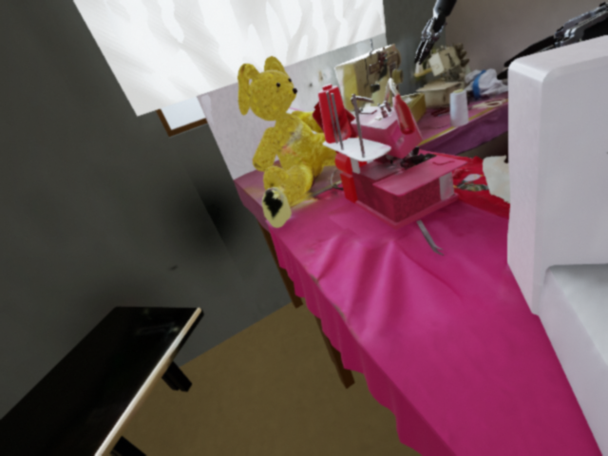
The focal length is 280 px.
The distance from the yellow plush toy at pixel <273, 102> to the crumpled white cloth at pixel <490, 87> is 0.879 metres.
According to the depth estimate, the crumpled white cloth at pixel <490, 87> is 1.093 metres from the camera.
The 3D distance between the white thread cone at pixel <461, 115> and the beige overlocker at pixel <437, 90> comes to 0.303 metres.
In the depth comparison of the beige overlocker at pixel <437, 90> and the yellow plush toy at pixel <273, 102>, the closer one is the yellow plush toy.
